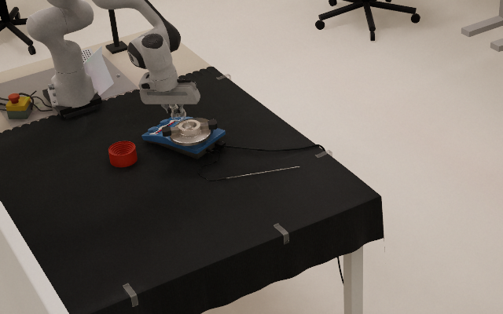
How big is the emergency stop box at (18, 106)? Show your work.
Physical span ≈ 9.4 cm
Edges: (5, 106), (30, 106)
Span in pixels = 30 - 5 = 25 px
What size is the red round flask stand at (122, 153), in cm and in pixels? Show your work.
Physical span ≈ 9.3 cm
Edges: (109, 156), (135, 152)
Span in pixels = √((135 - 109)² + (156 - 152)²) = 26 px
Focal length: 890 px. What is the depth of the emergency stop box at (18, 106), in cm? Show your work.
Distance = focal length · physical span / span in pixels = 890 · 9.4 / 25 = 334.6 cm
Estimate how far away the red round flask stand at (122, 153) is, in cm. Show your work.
Distance = focal length · physical span / span in pixels = 890 · 9.3 / 26 = 318.3 cm
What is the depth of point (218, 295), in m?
2.688
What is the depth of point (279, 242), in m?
2.726
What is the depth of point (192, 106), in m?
3.443
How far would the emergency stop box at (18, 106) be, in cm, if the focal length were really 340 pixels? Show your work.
Distance = focal length · physical span / span in pixels = 340 · 9.4 / 25 = 127.8 cm
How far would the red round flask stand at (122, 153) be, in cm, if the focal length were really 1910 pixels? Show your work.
Distance = focal length · physical span / span in pixels = 1910 · 9.3 / 26 = 683.2 cm
